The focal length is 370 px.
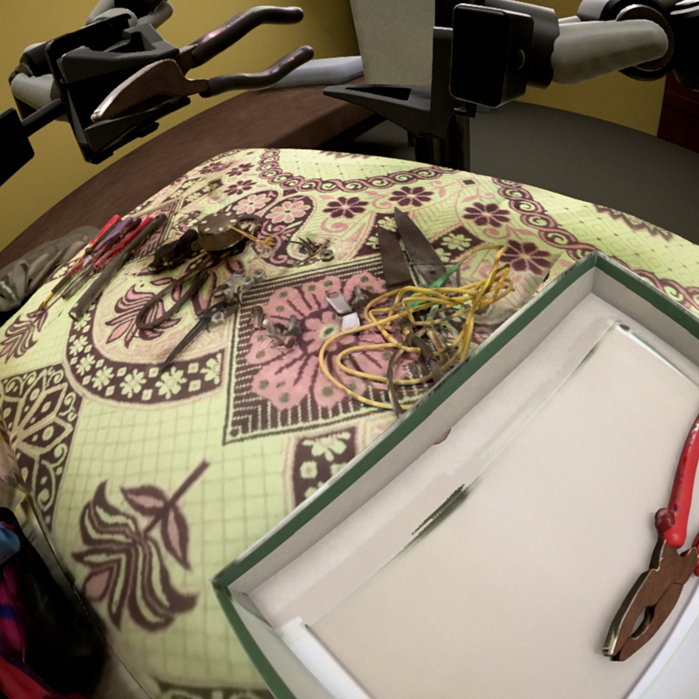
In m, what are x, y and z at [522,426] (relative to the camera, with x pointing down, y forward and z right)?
(0.051, 0.226, 0.115)

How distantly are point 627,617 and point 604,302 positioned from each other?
25.3cm

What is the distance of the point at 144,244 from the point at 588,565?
623 millimetres

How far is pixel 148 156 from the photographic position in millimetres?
1076

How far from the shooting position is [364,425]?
251mm

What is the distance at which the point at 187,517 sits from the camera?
223mm

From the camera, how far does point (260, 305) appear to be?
347 millimetres

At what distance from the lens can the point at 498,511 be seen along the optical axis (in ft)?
0.639

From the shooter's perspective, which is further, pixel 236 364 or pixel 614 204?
pixel 614 204

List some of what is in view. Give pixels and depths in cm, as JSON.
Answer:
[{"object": "black handled pliers", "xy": [164, 86], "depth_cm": 14.2}, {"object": "dark pointed metal blade", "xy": [419, 252], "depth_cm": 35.3}, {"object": "red handled pliers", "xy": [653, 582], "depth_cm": 12.7}]

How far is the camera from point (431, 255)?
347 millimetres

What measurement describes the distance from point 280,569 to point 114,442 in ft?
0.615

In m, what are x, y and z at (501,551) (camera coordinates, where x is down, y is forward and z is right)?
(0.115, 0.179, 0.087)

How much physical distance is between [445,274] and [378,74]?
1.293 ft

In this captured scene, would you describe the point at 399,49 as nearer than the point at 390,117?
No

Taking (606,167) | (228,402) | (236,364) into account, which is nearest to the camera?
(228,402)

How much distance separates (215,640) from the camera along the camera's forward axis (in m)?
0.168

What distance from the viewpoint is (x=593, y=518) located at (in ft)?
0.580
